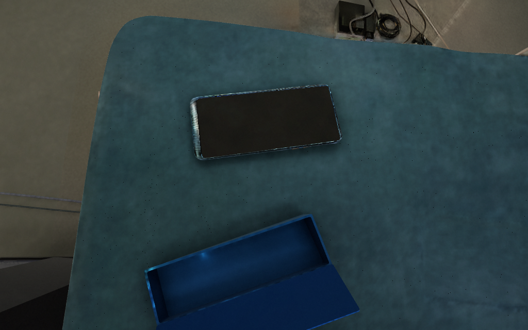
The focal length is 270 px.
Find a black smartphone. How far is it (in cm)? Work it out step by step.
Location: (286, 130)
Edges: (192, 129), (336, 112)
Size in the image = √((336 - 192)² + (129 - 112)²) = 145 px
Actual size ≈ 16.6 cm
Depth = focal length · actual size / size in the image = 270 · 16.6 / 145 = 30.9 cm
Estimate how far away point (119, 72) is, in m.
0.301
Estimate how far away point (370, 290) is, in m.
0.286
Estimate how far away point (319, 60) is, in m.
0.335
